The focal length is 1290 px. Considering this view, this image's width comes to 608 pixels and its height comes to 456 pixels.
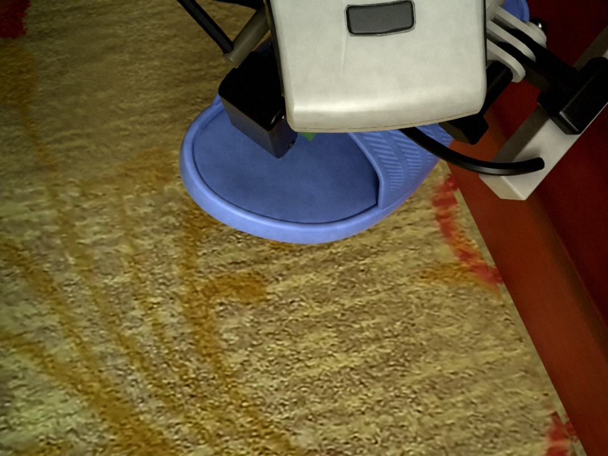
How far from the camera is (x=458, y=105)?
1.322 ft

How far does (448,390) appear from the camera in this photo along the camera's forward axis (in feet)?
2.456

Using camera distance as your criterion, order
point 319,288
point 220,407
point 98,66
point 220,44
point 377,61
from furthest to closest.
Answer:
point 98,66, point 319,288, point 220,407, point 220,44, point 377,61

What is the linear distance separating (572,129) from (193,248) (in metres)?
0.387

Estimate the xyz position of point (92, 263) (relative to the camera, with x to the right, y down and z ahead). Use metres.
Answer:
(-0.128, 0.021, 0.781)

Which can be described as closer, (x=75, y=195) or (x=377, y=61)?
(x=377, y=61)

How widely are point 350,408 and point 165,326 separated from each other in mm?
119

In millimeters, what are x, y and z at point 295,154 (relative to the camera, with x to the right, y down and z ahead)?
(-4, -34, 603)

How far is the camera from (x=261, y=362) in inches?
29.52

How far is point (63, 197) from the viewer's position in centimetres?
80.9

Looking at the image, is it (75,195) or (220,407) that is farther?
(75,195)

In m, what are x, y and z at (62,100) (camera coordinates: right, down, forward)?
(-0.159, -0.084, 0.856)

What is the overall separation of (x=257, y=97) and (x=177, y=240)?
0.310m

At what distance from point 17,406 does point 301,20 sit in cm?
39.5

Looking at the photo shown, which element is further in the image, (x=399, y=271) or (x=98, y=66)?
(x=98, y=66)

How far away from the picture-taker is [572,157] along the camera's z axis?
745mm

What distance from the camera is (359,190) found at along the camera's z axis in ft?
1.967

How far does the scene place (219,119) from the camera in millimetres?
599

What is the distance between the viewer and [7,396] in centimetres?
72.4

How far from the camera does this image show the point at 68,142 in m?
0.835

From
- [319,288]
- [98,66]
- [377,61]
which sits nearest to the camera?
[377,61]

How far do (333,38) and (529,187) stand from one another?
0.098m

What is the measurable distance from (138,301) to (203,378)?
0.212ft
